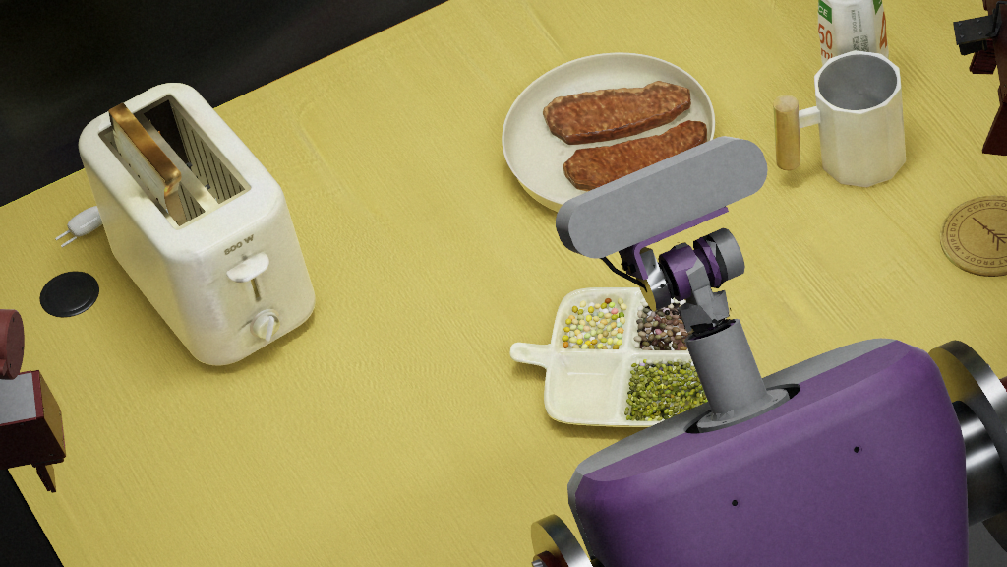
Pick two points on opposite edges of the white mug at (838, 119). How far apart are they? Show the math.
True size ≈ 12.4 cm
Edge pixels: (773, 124), (903, 116)
Size in pixels = √((903 - 773)² + (124 - 116)²) = 130 px
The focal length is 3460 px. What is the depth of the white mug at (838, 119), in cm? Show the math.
Depth = focal length · true size / size in pixels = 3460 · 12.4 / 130 = 330.0 cm
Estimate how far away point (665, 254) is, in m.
2.522
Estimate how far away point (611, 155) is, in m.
3.351
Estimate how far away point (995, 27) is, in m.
2.963
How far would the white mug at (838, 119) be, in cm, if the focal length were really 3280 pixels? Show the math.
Depth = focal length · true size / size in pixels = 3280 · 12.4 / 130 = 312.9 cm
